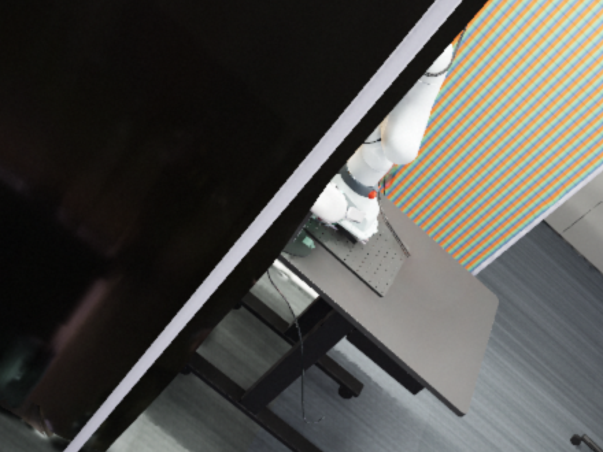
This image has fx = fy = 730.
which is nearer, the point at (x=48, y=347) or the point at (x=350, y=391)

Looks like the point at (x=48, y=347).

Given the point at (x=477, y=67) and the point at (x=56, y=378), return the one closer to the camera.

The point at (x=56, y=378) is closer to the camera.

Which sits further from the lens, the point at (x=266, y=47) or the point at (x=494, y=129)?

the point at (x=494, y=129)

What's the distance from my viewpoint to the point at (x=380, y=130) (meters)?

I'd estimate 2.15m.

